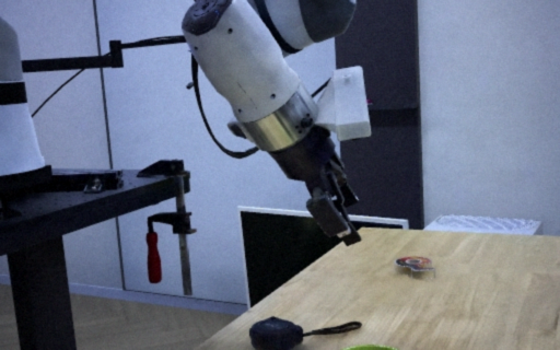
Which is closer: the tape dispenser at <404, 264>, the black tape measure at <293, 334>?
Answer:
The black tape measure.
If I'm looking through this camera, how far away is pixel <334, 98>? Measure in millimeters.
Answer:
766 millimeters.
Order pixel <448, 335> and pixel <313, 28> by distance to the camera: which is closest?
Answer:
Pixel <313, 28>.
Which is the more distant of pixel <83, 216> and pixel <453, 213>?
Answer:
Pixel <453, 213>.
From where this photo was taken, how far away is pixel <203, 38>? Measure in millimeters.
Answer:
683 millimeters.
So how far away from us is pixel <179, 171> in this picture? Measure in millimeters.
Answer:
1167 millimeters.
